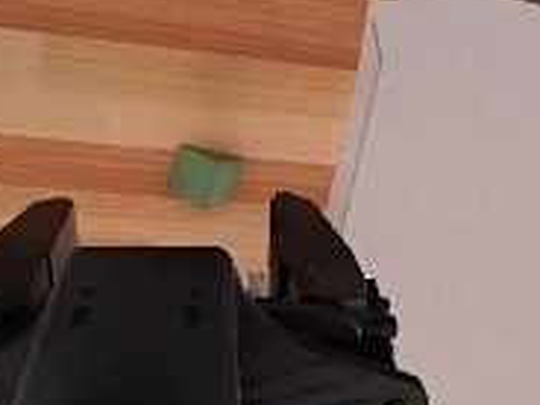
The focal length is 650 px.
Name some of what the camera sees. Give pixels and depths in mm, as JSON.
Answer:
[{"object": "green block", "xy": [195, 180], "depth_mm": 373}]

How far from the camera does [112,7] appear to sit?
333 mm

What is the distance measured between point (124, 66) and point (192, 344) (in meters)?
0.282

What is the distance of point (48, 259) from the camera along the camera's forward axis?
14.4cm

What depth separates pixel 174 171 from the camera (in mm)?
380

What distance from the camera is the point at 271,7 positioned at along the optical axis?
0.353 meters

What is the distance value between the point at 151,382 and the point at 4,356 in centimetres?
4.6

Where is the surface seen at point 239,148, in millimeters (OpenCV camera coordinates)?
(-20, -33, 385)

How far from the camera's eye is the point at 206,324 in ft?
0.312

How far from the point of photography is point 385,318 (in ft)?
0.478

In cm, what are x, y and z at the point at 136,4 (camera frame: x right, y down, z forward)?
(-7.2, -10.6, 33.5)

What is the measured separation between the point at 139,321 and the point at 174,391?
1.4 centimetres

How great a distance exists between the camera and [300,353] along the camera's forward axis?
0.122 metres

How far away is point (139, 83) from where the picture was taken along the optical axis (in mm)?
355

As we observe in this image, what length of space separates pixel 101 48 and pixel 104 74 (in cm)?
1.5
